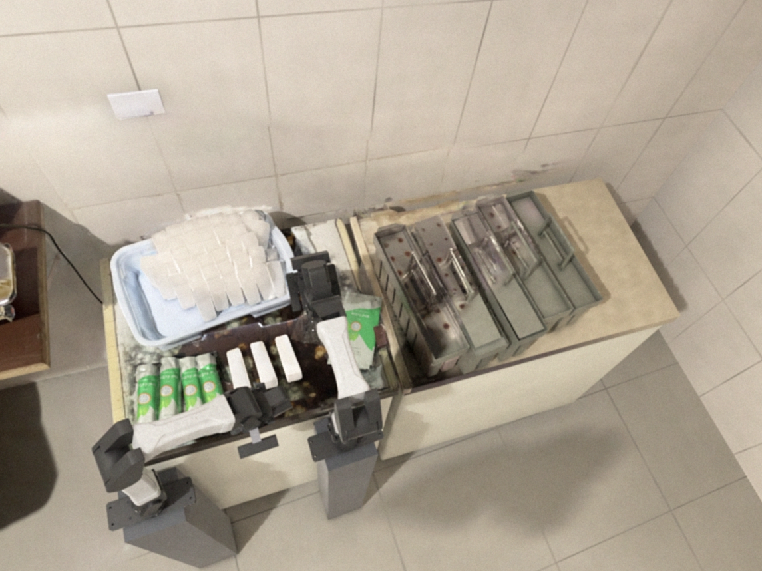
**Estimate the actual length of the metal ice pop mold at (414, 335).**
Along its longest axis, the metal ice pop mold at (414, 335) measures 0.46 m.

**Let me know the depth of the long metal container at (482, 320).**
The depth at the long metal container at (482, 320) is 1.56 m.

